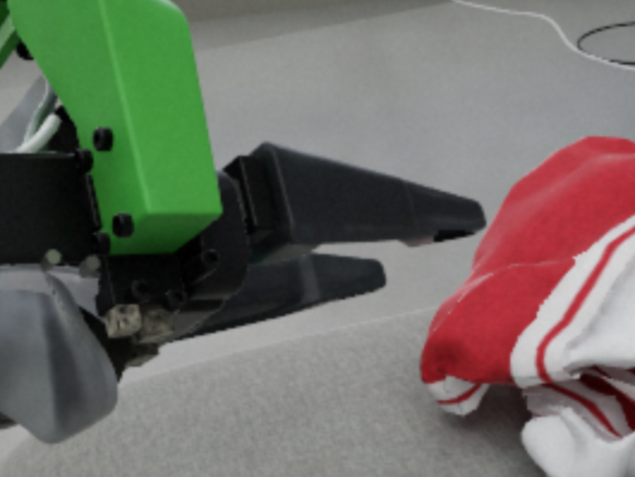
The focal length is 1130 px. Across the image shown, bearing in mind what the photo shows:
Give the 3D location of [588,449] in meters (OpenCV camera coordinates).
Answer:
(0.088, 0.068, 0.365)

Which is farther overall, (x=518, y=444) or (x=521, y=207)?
(x=521, y=207)

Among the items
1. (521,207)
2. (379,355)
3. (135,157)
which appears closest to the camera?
(135,157)

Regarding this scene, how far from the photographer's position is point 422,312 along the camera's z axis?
56.0 cm

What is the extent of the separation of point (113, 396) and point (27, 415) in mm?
39

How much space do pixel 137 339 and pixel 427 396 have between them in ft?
0.796

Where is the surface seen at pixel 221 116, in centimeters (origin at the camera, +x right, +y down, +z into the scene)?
(-19.2, -24.4, 228.0)

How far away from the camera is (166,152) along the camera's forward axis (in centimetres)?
21.8

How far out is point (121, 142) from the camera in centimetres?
21.7

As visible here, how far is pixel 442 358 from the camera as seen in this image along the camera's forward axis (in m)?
0.411

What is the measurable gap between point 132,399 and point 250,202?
0.288 m

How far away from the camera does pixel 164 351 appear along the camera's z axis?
137.0 centimetres

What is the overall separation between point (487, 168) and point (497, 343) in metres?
1.417

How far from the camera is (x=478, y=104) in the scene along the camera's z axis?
211.3cm

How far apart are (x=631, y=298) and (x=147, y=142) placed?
0.745ft

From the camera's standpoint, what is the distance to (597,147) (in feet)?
1.570

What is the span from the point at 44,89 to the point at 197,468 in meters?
0.225

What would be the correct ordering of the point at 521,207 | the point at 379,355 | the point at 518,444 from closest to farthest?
the point at 518,444 → the point at 521,207 → the point at 379,355

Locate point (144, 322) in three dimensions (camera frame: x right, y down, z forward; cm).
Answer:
(-3.5, 1.7, 23.1)

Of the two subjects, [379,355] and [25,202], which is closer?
[25,202]

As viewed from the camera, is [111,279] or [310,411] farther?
[310,411]

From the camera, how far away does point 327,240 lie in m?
0.255

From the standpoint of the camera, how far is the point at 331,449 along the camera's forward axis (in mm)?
431
